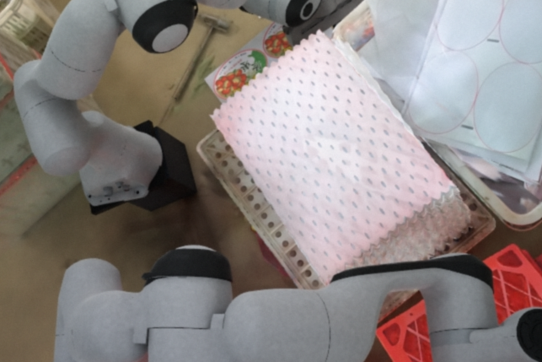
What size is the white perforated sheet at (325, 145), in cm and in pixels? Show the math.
Physical size: about 36.3 cm
Edges: (268, 67), (388, 232)
Size in the image = sqrt((388 - 268)^2 + (232 - 67)^2) = 204 px
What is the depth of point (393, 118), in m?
1.085
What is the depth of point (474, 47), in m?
1.205
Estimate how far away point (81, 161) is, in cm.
123.2
